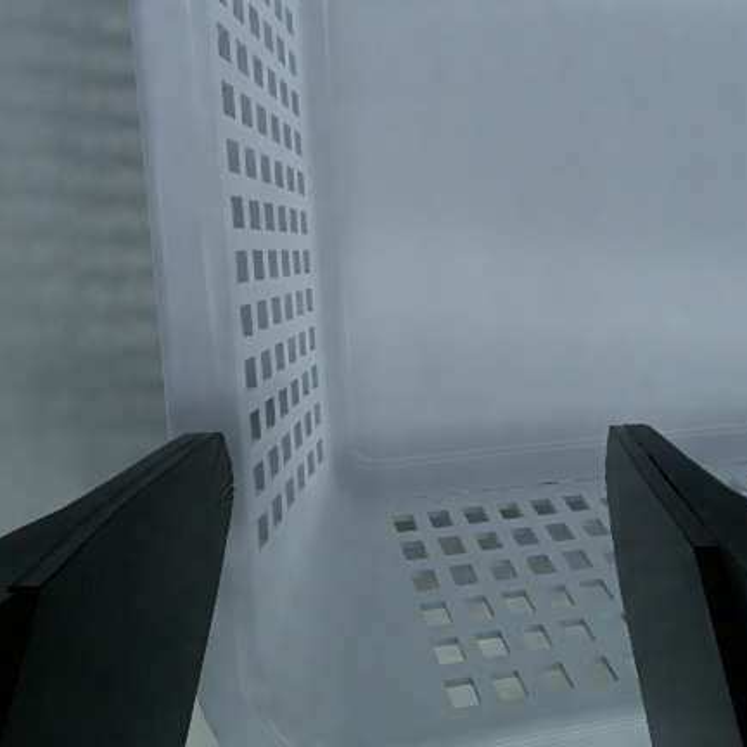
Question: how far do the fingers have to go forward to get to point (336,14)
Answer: 16.6 cm

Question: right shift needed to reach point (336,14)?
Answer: no

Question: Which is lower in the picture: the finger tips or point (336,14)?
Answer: the finger tips

